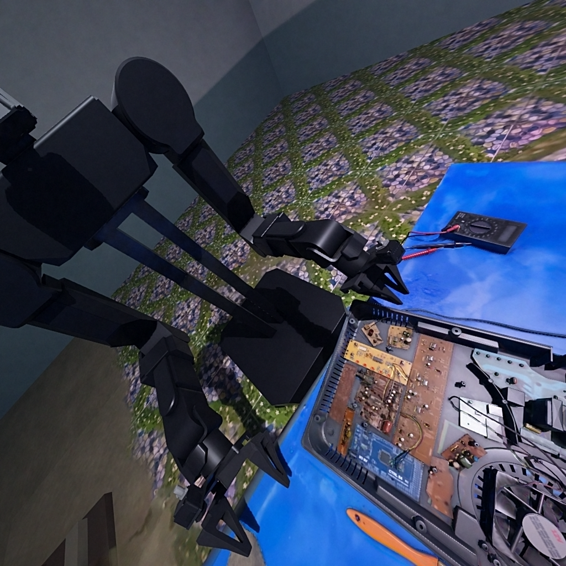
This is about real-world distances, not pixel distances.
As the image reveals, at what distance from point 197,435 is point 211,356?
132.3 centimetres

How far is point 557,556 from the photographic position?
0.21 metres

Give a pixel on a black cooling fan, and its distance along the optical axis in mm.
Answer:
[546,547], 217 mm

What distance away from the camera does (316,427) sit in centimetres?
37.5

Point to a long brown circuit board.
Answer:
(410, 420)

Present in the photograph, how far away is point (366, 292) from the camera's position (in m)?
0.38

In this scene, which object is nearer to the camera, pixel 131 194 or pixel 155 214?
pixel 131 194

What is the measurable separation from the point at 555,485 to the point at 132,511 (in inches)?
77.92

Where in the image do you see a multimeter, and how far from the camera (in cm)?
(498, 233), 39.9 cm

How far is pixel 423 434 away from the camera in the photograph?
315mm

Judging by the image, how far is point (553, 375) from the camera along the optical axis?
290 mm

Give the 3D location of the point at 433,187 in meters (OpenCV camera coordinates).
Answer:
(1.000, -0.633, 1.300)

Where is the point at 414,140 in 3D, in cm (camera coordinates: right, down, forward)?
(106.6, -116.1, 159.1)

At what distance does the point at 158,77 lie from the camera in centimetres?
32.9

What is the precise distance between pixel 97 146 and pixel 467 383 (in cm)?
71.5

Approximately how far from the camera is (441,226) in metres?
0.48

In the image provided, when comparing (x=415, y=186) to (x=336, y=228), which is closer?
(x=336, y=228)

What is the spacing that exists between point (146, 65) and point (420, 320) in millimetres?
645

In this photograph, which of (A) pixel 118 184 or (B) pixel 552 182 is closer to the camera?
(A) pixel 118 184

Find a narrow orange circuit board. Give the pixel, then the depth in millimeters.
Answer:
(350,413), 371 millimeters

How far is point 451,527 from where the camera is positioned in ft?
0.87

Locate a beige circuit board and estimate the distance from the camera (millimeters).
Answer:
(400, 333), 400 millimeters

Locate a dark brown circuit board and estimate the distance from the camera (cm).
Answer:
(372, 382), 36.7 cm
